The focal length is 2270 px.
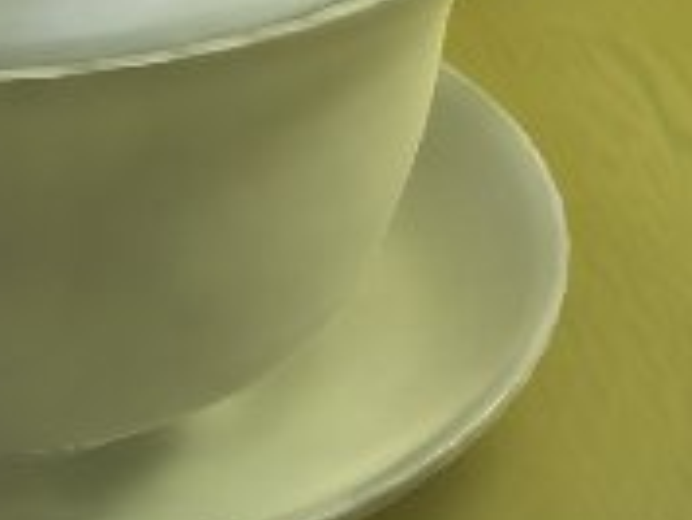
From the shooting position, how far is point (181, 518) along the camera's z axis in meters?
0.193

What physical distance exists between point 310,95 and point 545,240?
0.047 meters

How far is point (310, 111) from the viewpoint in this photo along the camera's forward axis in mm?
170

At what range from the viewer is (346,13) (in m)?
0.158

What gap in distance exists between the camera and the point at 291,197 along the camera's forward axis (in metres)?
0.175

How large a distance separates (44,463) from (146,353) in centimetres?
3.1

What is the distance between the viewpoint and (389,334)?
0.702 feet

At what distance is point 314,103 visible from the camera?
6.68 inches

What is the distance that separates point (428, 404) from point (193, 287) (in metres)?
0.031

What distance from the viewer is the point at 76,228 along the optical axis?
166 millimetres

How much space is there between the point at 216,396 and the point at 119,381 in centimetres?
1.2

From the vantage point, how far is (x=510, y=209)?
21.7cm

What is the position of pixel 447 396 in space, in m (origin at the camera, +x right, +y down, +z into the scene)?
(0.009, 0.012, 0.195)

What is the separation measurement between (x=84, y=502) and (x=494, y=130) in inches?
2.23

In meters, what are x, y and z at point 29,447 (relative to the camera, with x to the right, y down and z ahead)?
(-0.025, 0.015, 0.185)

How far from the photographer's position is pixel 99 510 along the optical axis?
198 millimetres

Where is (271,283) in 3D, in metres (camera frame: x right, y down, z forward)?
(-0.006, 0.002, 0.180)
